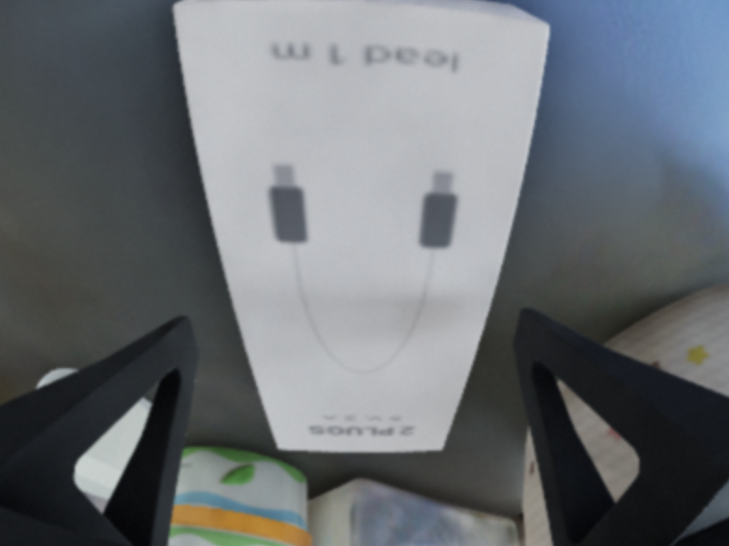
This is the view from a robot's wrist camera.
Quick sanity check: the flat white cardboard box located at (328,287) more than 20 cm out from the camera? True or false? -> False.
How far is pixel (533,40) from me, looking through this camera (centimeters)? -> About 7.5 cm.
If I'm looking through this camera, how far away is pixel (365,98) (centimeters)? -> About 8.4 cm.
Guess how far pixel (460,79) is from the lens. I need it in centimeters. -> About 8.1 cm.
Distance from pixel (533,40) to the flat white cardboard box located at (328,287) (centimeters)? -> About 7.9 cm.
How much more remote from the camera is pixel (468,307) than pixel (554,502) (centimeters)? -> About 3.5 cm.
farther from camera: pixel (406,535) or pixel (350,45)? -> Pixel (406,535).
